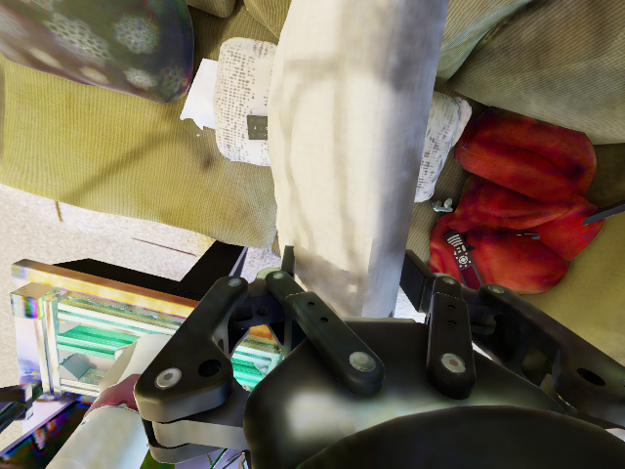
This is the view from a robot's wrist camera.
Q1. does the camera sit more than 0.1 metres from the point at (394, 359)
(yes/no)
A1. No

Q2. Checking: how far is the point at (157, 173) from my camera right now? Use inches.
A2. 29.2 inches, roughly.

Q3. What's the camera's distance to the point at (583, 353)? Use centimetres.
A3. That's 8.1 centimetres.

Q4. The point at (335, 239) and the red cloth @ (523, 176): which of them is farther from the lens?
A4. The red cloth @ (523, 176), I'd say.

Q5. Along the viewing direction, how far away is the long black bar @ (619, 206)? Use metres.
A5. About 0.605 metres from the camera.

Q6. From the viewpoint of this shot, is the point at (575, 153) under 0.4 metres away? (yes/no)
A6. No

